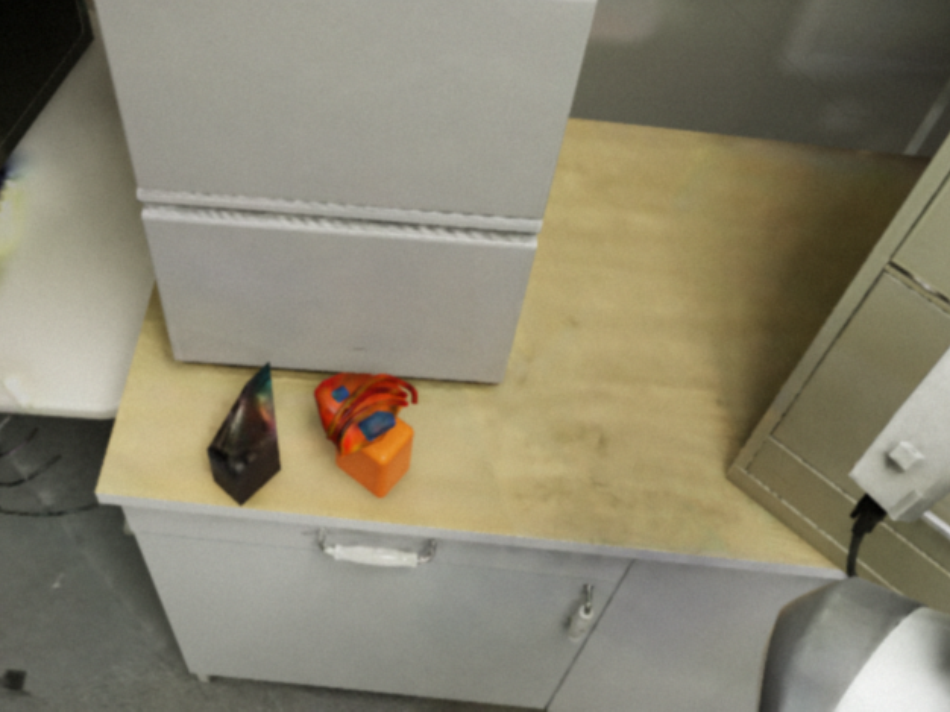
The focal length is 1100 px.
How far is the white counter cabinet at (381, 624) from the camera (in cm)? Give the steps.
True size ≈ 60.7 cm
Edge pixels: (161, 602), (582, 645)
Size in the image = √((582 - 161)² + (645 - 602)²) = 423 px
Depth = focal length × true size / size in the image = 1100 × 60.7 / 423 = 157.8 cm
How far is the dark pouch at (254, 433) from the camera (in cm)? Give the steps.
True size ≈ 6.7 cm
Edge pixels: (214, 438), (277, 431)
Size in the image = √((277 - 214)² + (438 - 431)²) = 63 px
Depth = focal length × true size / size in the image = 1100 × 6.7 / 63 = 117.0 cm
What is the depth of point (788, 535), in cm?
124.8
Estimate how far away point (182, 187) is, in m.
1.015
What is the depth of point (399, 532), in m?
1.238
